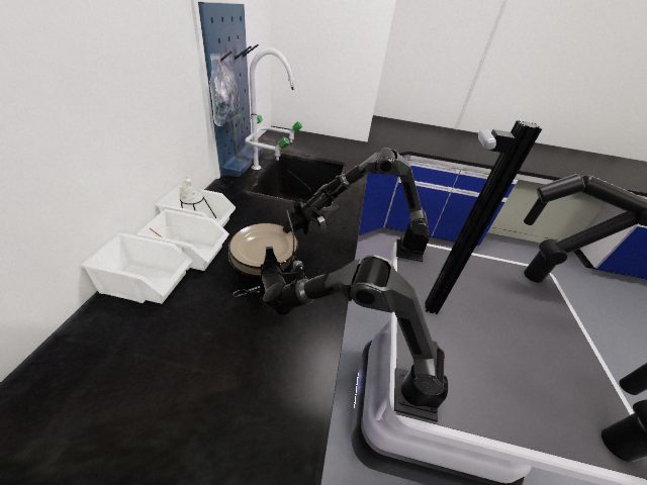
Does the camera see the empty white bin seen at (113, 271) at a greater distance than the clear glass flask seen at (187, 195)? Answer in JSON. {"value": false}
Depth reading at the point at (243, 13) in centimeters? Answer in JSON. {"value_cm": 138.2}
Which would the camera see as farther away: the point at (607, 441) or the point at (308, 234)? Answer in JSON. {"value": "point at (308, 234)"}
From where the camera stands, is the point at (237, 150) or the point at (181, 61) closer? Answer in JSON. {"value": "point at (181, 61)"}
